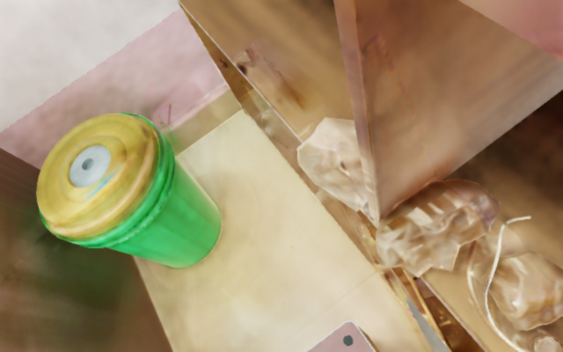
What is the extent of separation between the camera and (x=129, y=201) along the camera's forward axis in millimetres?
630

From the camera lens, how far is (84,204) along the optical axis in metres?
0.649

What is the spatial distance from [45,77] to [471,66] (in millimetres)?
804

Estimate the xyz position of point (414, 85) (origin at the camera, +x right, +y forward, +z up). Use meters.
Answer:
(0.088, 0.246, 0.059)

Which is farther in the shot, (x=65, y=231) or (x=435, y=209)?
(x=65, y=231)

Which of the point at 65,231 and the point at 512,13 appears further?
the point at 65,231

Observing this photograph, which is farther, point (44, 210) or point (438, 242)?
point (44, 210)

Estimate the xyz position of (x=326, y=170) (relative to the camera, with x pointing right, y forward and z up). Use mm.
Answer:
(55, 451, 7)

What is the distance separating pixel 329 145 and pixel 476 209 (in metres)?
0.172

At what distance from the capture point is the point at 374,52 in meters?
0.197

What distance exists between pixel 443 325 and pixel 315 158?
463mm

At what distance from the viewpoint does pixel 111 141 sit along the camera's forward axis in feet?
2.245

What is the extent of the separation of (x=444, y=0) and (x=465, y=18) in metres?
0.033

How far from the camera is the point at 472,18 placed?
8.93 inches

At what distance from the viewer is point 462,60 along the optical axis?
0.257 meters

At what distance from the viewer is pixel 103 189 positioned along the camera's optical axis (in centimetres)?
64.4

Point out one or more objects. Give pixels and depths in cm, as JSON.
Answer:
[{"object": "green bin", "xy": [164, 220], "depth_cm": 72.1}, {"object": "green container", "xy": [71, 201], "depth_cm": 65.9}]

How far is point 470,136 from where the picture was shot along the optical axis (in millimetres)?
383
